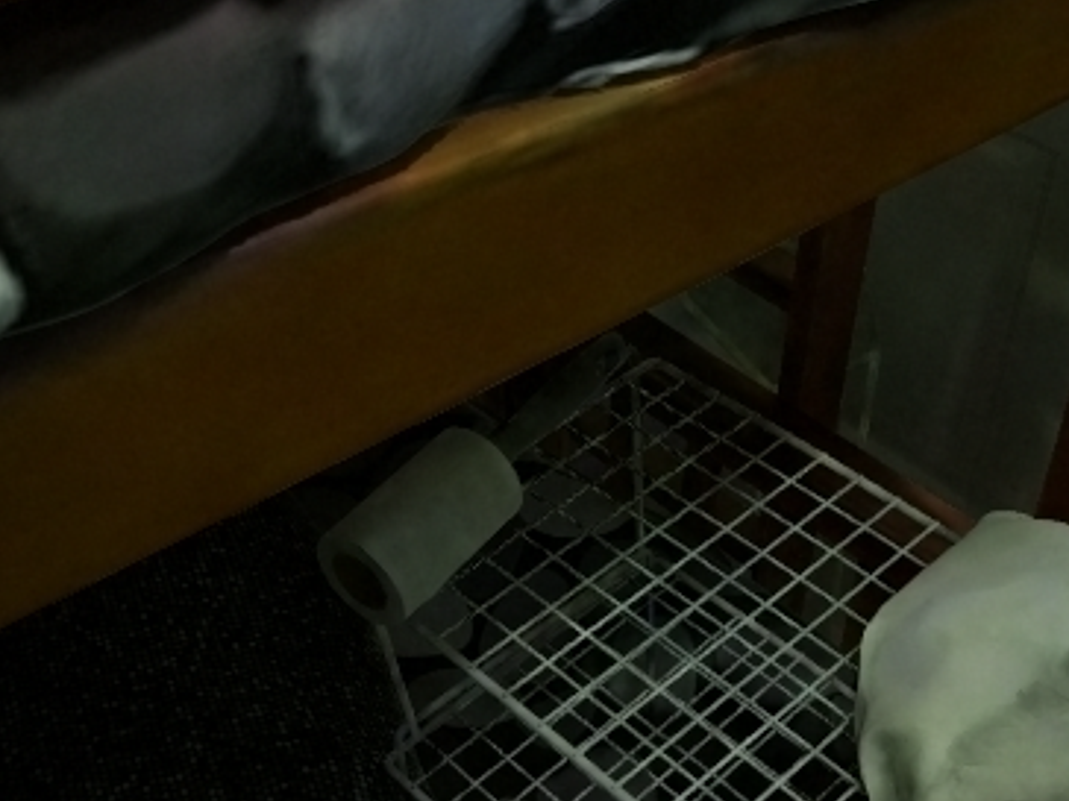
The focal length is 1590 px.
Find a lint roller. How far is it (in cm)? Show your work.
Position in the image: (368, 567)
Edge pixels: (443, 428), (519, 507)
Size in the image = √((519 - 443)² + (507 - 428)²) = 110 px
True size ≈ 6.0 cm
Distance = focal length × true size / size in the image = 1590 × 6.0 / 110 = 86.7 cm
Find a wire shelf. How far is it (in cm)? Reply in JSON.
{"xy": [565, 746], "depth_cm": 78.7}
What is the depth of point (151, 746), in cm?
102.8
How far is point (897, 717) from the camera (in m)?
0.738
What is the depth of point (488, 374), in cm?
53.3
